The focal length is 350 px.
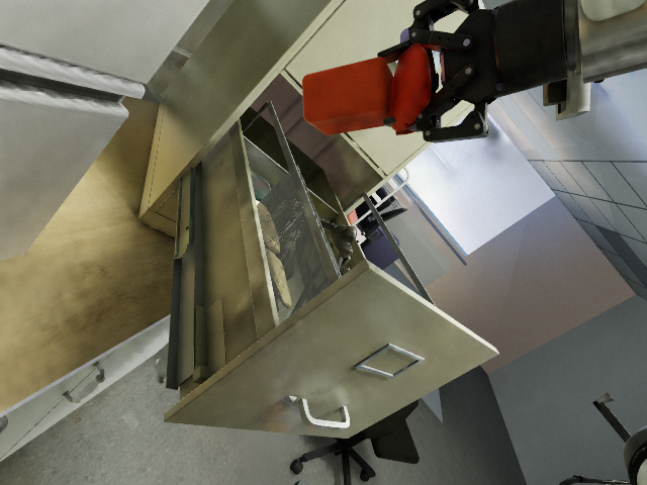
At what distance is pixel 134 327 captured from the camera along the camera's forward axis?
23.01 inches

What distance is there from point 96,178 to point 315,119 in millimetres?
582

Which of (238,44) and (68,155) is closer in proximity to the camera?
(68,155)

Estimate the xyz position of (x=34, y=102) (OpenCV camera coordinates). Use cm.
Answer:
(-24.3, -11.8, 29.2)

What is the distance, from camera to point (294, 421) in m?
0.493

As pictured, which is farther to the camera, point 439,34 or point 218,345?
point 218,345

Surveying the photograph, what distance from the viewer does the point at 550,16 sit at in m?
0.260

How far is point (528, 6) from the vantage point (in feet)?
0.893

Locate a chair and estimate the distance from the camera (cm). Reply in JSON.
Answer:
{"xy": [392, 434], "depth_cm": 183.2}

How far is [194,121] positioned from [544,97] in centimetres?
68.9

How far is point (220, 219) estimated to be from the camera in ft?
1.815

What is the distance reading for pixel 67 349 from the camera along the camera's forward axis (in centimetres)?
48.5

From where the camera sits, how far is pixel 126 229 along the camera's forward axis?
0.710 m

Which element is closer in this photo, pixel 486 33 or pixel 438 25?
pixel 486 33

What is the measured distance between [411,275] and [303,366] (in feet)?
1.116

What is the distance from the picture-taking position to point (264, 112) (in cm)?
137.4

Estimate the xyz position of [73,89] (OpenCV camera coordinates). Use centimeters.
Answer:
(-23.7, -14.5, 32.9)

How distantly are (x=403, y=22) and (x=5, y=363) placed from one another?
0.776 metres
